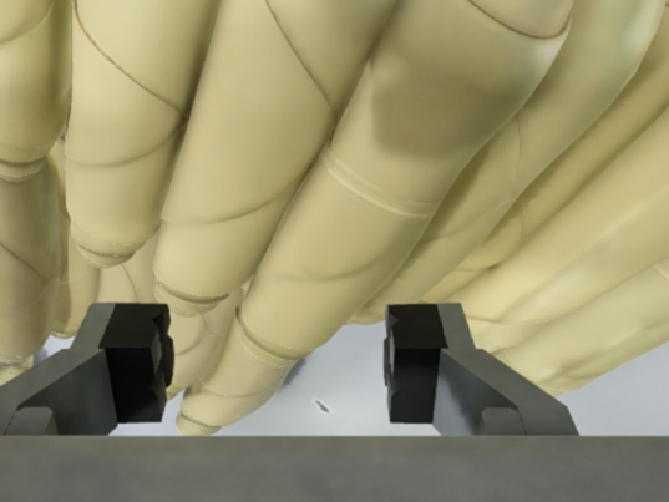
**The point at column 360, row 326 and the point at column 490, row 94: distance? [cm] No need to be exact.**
21

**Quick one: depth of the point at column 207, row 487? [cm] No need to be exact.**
9

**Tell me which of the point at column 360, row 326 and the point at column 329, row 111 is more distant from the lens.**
point at column 360, row 326

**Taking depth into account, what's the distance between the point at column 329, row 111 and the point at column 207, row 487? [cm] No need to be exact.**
11

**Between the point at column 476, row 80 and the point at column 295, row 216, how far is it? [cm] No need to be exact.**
7

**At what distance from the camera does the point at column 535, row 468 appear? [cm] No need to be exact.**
10

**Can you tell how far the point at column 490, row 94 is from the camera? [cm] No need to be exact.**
16

